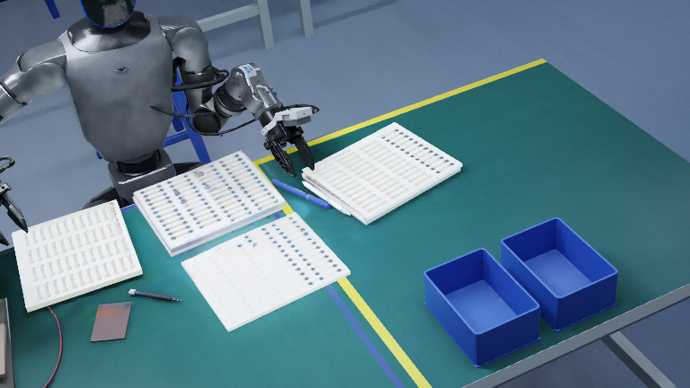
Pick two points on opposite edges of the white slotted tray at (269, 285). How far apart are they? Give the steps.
True size: about 24.1 cm
Edge pixels: (204, 297), (322, 241)
Size in pixels = sqrt((322 - 204)^2 + (297 - 241)^2) = 131 px
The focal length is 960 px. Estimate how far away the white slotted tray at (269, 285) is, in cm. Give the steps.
Depth = focal length * true size / size in pixels = 960 * 24.1 / 131 = 176.6 cm
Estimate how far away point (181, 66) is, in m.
1.93
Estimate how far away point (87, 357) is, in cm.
162.4
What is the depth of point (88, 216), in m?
1.93
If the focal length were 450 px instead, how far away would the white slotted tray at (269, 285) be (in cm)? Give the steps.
Depth = focal length * true size / size in pixels = 450 * 24.1 / 131 = 82.8 cm
